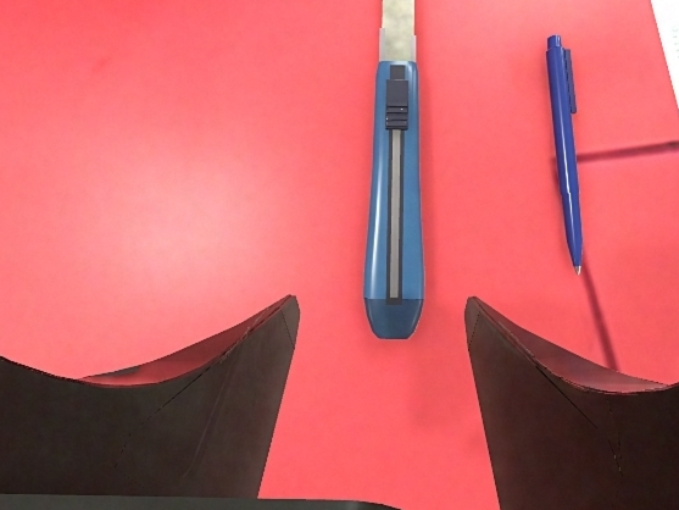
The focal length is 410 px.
From this vantage point, how far off is the blue pen near column 562, row 112? Tell me briefly.
Roughly 20.4 centimeters from the viewpoint.
Which would the camera see as farther away: the blue utility knife near column 401, row 282 or the spot at column 240, row 488? Tell me briefly.
The blue utility knife near column 401, row 282 lies farther out.
What distance separates the spot at column 221, row 437 from the camera? Tell me briefly.
The spot at column 221, row 437 sits about 9.8 centimeters away.
If I'm looking through this camera, how far away is the spot at column 383, row 186? Tell me briefly.
I'd say 21.1 centimeters.
How far off is the spot at column 523, row 483 from the blue utility knife near column 401, row 282? Tell me briefly.
Close to 12.5 centimeters.
Of the spot at column 571, row 426 and the spot at column 523, row 483, is the latter farther from the camera? Write 1 for yes and 0 for no.
1
How far back from the lens is the spot at column 198, row 408? Tell me briefly.
Roughly 8.6 centimeters from the viewpoint.
Checking: how far is the spot at column 617, row 422 from my camera right now? Tell me briefly.
Roughly 5.3 centimeters from the viewpoint.
